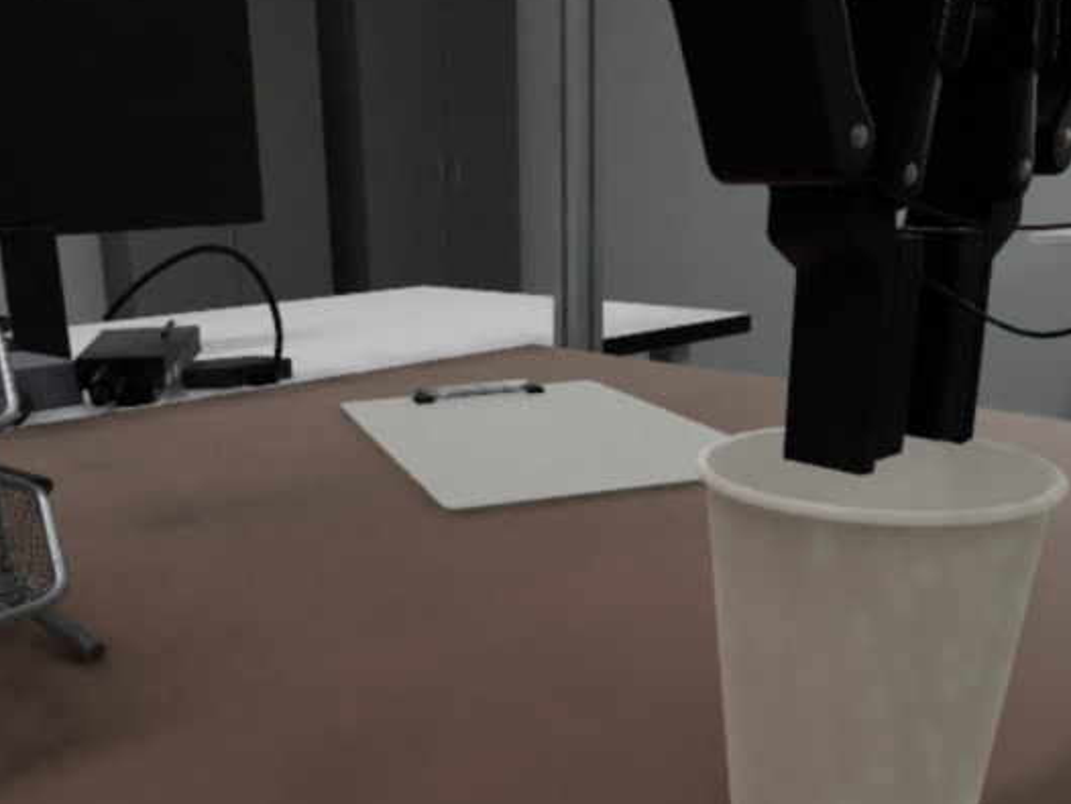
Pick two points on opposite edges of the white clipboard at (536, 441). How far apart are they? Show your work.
Real size: about 22.2 cm
Edge pixels: (387, 455), (706, 426)
Apparent size = sqrt((706 - 387)^2 + (455 - 426)^2) = 320 px
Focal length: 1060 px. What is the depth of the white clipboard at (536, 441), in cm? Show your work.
Depth = focal length * real size / apparent size = 1060 * 22.2 / 320 = 73.5 cm
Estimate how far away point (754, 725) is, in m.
0.25
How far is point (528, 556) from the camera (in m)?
0.50
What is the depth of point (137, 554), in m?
0.53
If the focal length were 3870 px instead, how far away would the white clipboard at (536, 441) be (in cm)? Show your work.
Depth = focal length * real size / apparent size = 3870 * 22.2 / 320 = 268.5 cm
